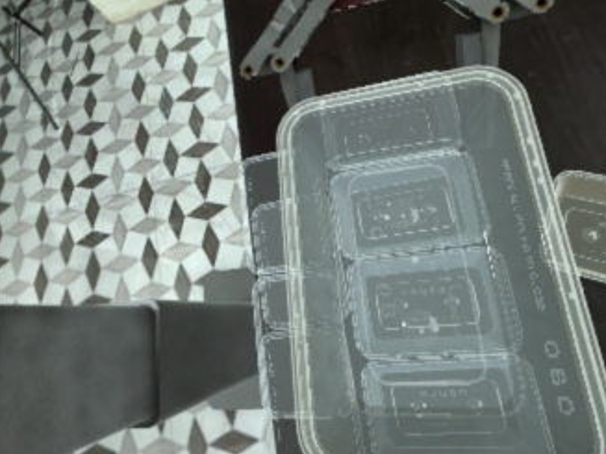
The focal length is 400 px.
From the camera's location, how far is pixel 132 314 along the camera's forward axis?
496mm

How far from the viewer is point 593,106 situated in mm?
528

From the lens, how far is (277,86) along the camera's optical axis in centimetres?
62.0

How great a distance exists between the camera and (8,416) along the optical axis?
0.32 meters

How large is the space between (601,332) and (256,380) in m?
0.96

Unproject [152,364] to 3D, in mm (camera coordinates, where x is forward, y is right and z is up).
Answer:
(526, -207, -180)

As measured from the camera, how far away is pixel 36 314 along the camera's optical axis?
1.157ft

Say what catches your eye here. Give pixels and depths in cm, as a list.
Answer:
- clear lid (451, 317): 17.8 cm

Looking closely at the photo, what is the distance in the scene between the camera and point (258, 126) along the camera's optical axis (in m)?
0.61

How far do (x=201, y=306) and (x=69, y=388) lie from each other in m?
0.29

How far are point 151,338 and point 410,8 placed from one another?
607mm

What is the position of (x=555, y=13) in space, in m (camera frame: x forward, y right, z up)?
(0.558, 0.329, 0.289)

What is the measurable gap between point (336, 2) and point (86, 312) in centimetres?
39.5

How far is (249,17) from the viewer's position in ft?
2.15

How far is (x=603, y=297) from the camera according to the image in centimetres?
49.1
